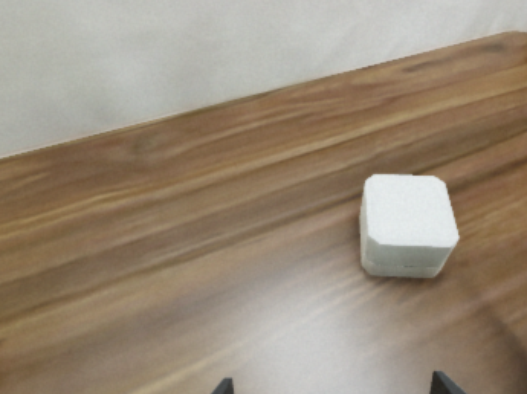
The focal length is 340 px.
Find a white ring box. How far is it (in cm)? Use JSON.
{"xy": [407, 223], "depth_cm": 18.4}
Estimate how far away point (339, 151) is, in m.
0.282
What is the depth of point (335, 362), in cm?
17.8
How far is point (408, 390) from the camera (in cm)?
16.9
